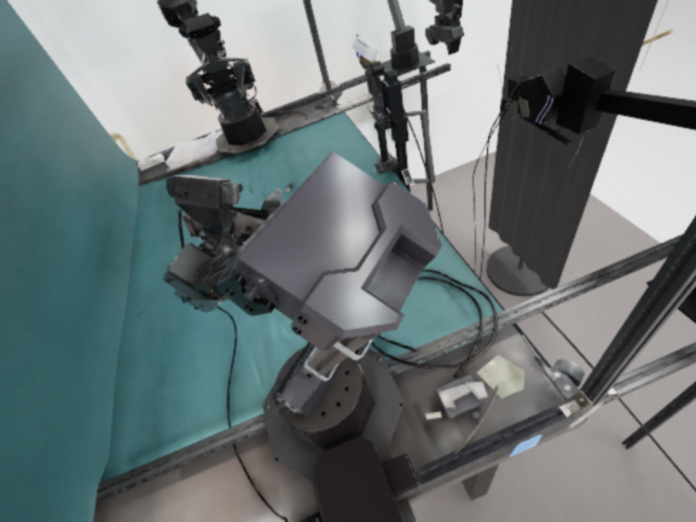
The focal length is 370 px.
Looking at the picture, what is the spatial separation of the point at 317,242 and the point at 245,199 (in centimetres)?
87.0

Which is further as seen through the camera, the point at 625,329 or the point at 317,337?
the point at 625,329

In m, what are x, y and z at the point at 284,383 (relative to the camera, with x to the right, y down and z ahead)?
(-0.078, 0.150, 0.451)

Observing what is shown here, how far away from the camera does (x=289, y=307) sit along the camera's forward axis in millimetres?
189

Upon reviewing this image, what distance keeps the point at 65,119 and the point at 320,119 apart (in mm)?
700

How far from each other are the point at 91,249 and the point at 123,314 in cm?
17.3

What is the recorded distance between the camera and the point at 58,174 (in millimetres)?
827

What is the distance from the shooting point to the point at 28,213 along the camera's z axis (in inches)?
27.07

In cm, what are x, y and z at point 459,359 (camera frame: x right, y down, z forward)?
(17.8, 15.8, 59.7)

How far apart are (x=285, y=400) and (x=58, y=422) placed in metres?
0.421

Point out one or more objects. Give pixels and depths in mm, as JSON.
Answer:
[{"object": "coiled black cable", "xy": [477, 341], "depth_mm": 583}]

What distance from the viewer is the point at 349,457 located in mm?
462

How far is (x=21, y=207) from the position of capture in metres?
0.675

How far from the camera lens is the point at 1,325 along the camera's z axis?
1.773 ft

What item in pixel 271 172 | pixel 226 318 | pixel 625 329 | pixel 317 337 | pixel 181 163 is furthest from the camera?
pixel 181 163

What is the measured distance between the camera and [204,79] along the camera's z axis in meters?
0.839

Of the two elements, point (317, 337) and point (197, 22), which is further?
point (197, 22)

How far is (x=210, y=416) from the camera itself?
2.026ft
